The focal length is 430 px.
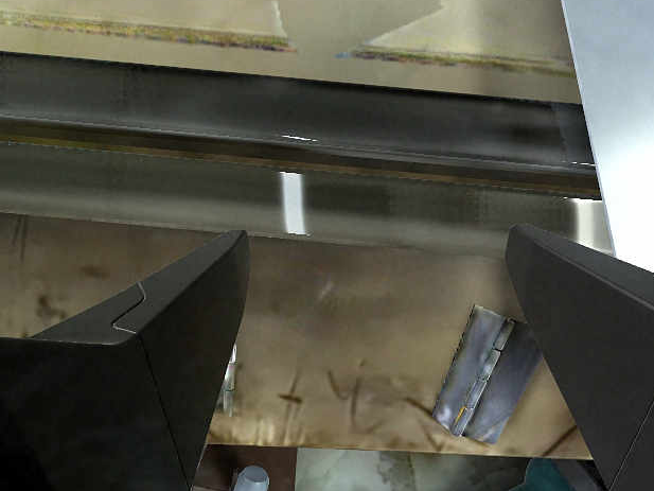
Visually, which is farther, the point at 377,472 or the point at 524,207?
the point at 377,472

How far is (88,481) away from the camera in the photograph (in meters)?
0.051

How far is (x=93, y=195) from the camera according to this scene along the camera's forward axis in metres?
0.141

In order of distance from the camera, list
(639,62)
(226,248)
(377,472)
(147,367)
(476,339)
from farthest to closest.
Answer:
1. (377,472)
2. (476,339)
3. (639,62)
4. (226,248)
5. (147,367)

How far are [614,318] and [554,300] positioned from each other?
0.016m

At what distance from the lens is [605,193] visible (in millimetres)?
133

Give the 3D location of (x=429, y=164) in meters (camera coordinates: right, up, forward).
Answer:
(0.036, 0.028, 0.152)

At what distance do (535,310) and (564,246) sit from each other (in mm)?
15

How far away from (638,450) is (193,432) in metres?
0.075

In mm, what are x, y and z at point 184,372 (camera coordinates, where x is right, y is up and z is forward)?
(-24, -22, 74)

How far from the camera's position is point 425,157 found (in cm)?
14.5

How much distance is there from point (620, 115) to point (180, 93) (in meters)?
0.141

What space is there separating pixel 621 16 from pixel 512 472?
0.954 feet

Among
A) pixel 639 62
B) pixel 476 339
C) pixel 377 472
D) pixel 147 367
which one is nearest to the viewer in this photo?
pixel 147 367

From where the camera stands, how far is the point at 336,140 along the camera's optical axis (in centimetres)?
14.3

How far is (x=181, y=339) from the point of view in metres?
0.072

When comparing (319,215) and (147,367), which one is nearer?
(147,367)

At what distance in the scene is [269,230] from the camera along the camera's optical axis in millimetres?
140

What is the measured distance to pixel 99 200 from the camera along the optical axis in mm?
141

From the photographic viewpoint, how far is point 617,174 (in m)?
0.133

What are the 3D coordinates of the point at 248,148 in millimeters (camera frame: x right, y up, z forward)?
(-28, 34, 154)

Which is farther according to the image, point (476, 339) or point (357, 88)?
point (476, 339)

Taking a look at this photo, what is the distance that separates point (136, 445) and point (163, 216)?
0.303 feet
